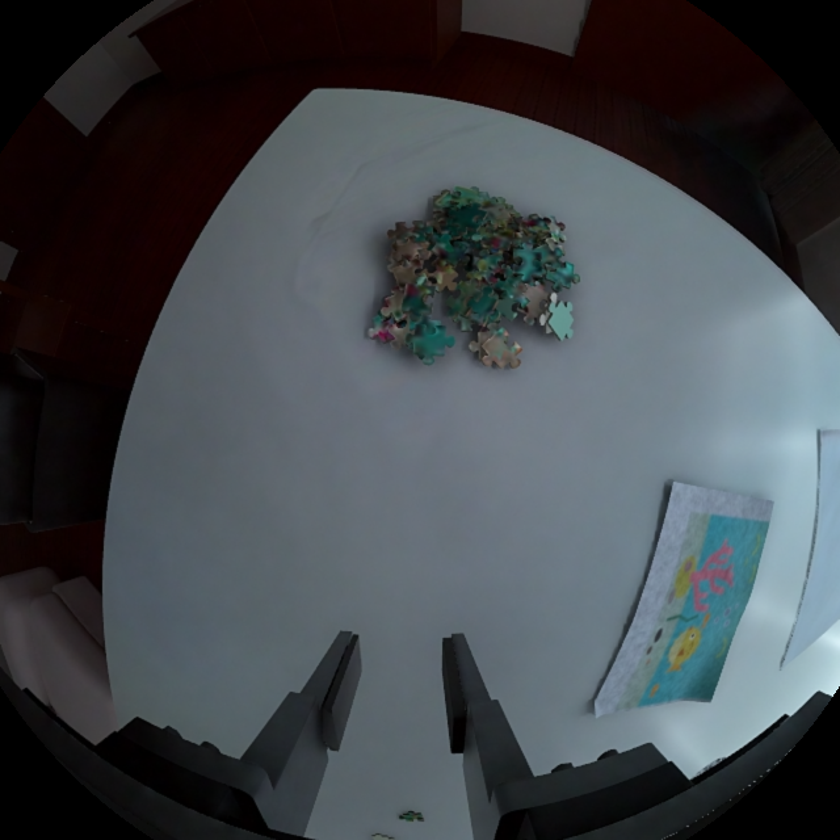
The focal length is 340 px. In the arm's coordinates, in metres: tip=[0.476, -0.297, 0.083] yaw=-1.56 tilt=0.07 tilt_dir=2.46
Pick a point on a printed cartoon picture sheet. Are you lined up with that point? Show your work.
Printed cartoon picture sheet: pixel (694, 566)
Going straight down, the gripper lands at: (410, 599)
Error right in the picture ~ 0.156 m
Error up in the picture ~ 0.000 m
Picture right, in the arm's axes = (cos(yaw), sin(yaw)) = (cos(-1.56), sin(-1.56)) = (0.011, -1.000)
Picture up, in the arm's axes = (-sin(yaw), cos(yaw)) = (1.000, 0.011)
Move = error right * picture right + error up * picture up = 0.156 * (0.011, -1.000) + 0.000 * (1.000, 0.011) = (0.002, -0.156) m
New position = tip + move = (0.476, -0.297) + (0.002, -0.156) = (0.478, -0.453) m
Length of the move = sqrt(0.002**2 + (-0.156)**2) = 0.156 m
Lined up (within 0.02 m)? 0.156 >= 0.02, so no
